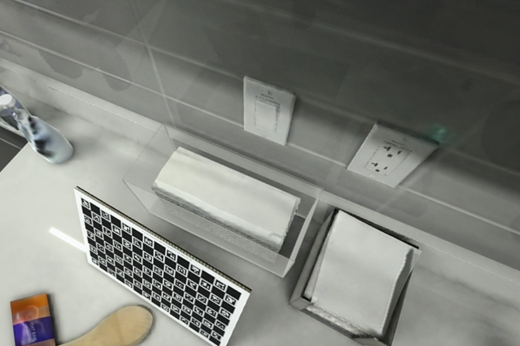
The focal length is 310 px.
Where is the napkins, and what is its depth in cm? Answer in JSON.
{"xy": [350, 266], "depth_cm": 49.5}
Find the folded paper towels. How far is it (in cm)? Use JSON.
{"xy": [240, 208], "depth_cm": 51.0}
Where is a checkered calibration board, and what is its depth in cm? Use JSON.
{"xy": [121, 244], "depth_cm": 49.5}
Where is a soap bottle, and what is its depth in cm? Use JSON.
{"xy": [52, 149], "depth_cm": 66.0}
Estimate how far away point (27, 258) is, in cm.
61.1
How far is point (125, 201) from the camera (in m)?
0.66
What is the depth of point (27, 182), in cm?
68.9
